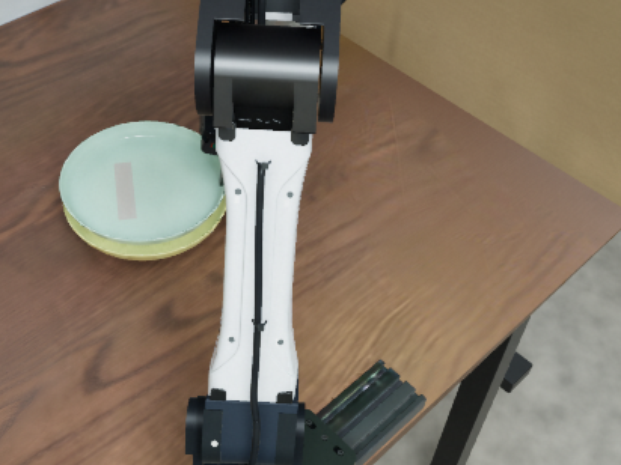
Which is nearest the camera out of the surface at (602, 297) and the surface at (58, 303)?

The surface at (58, 303).

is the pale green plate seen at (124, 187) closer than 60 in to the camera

Yes.

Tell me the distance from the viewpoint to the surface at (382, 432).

30.7 in.

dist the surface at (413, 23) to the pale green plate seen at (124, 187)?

17.3 in.

